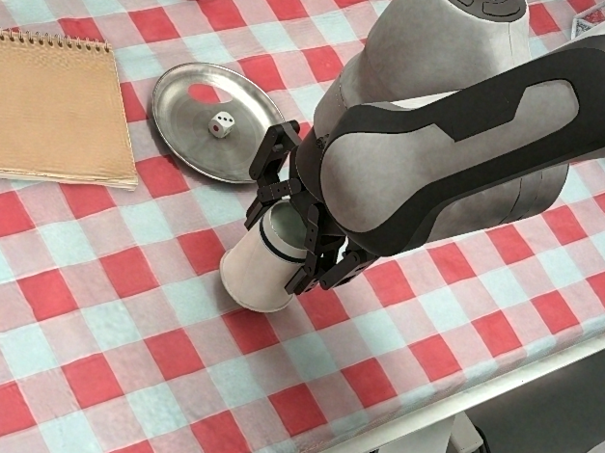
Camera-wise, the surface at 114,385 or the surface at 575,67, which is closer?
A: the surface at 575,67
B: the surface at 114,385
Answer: A
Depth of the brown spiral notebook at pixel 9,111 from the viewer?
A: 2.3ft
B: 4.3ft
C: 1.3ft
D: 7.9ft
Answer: B
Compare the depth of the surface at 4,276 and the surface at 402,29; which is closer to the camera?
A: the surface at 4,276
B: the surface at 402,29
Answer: B
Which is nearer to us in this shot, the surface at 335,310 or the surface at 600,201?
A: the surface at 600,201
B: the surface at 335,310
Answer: B
